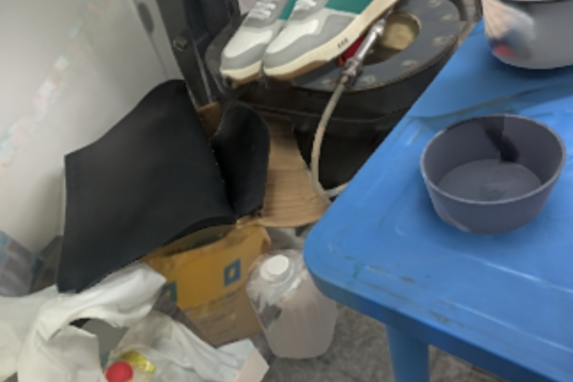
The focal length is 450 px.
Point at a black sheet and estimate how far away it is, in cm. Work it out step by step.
Position in the image: (117, 174)
Edges: (65, 212), (266, 123)
Apparent size = √((266 − 65)² + (212 − 123)²) = 220 px
Physical size ≈ 36.7 cm
Distance from the camera = focal length × physical size ÷ apparent size = 450 × 36.7 ÷ 220 = 75.1 cm
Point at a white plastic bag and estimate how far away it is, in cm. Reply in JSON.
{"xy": [23, 336], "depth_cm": 59.3}
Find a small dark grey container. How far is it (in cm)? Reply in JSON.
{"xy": [471, 186], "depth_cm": 31.2}
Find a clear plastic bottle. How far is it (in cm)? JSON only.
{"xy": [276, 303], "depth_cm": 64.7}
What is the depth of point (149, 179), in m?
0.674
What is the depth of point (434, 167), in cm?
31.4
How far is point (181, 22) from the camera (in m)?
0.811
